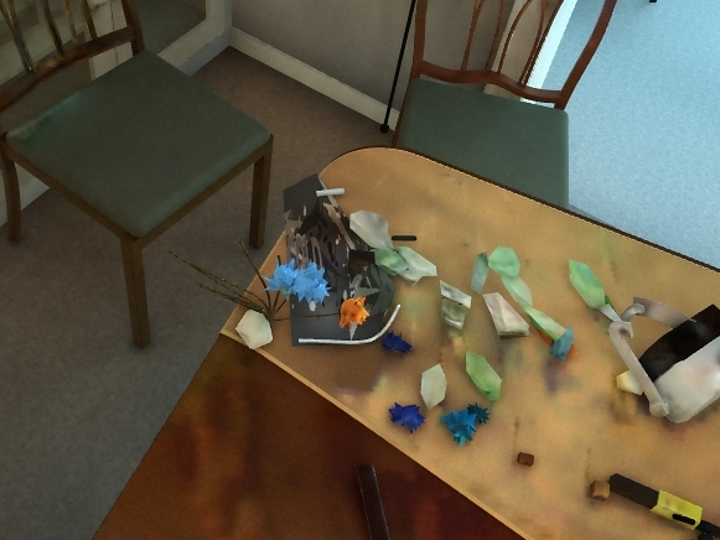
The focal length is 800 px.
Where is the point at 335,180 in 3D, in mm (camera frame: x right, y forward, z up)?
(-41, 1348, 151)

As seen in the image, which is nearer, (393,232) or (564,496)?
(564,496)

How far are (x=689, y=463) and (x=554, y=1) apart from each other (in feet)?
4.200

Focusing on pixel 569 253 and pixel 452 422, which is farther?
pixel 569 253

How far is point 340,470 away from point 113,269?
1.249 meters

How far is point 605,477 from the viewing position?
1.088 metres

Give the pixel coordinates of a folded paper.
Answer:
(496, 261)

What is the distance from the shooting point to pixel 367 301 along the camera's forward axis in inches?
47.09

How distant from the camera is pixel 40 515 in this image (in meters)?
1.698

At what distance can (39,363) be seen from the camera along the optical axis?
1.907 metres

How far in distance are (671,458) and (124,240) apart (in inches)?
43.68

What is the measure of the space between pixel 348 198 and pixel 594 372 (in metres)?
0.475

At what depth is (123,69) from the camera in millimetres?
1894

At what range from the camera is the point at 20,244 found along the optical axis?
210.1cm

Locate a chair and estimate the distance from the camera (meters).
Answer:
(480,133), 1.939 meters

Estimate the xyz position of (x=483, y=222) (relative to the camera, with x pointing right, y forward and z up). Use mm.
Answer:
(207, 1339, 80)

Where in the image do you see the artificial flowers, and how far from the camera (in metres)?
(249, 331), 1.129 metres

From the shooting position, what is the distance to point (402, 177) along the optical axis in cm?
137.4

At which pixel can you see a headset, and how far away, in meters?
(683, 385), 1.104 meters

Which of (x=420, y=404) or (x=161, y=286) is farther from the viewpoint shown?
(x=161, y=286)

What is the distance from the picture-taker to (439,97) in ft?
6.556
